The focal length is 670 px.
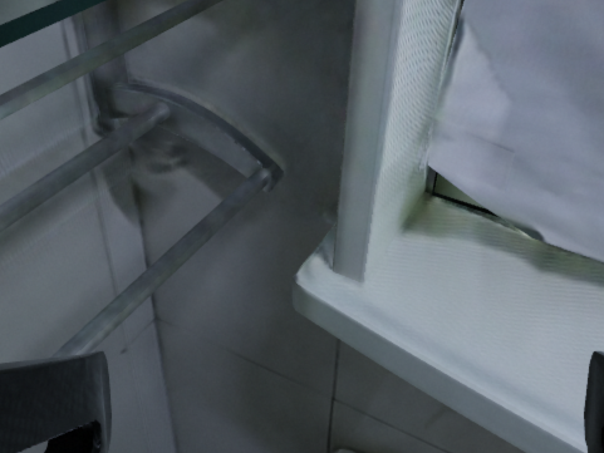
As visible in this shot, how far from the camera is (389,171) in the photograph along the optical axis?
0.305 metres

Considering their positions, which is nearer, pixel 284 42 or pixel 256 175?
pixel 284 42

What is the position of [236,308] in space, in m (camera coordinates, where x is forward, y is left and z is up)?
(0.559, 0.054, -0.068)

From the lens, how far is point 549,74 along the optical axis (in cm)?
30.7

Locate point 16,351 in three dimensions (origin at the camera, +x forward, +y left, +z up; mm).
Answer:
(475, 200, -88)

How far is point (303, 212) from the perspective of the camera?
45.8 centimetres

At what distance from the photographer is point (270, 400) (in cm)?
61.6

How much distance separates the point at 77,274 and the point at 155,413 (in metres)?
0.247

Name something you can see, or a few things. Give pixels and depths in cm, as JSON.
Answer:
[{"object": "chrome towel rail", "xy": [166, 107], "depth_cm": 43.4}]

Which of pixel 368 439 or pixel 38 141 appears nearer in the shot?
pixel 38 141

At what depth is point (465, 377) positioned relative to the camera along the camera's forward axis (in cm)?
28.9

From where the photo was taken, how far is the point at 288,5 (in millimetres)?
372

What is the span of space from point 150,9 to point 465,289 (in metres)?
0.259

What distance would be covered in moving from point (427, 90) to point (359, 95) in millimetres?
60

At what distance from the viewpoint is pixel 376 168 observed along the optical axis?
0.288 meters

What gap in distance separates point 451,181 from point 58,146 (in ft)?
0.836

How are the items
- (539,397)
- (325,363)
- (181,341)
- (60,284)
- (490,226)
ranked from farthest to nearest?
(181,341), (325,363), (60,284), (490,226), (539,397)

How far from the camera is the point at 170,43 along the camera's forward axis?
429 mm
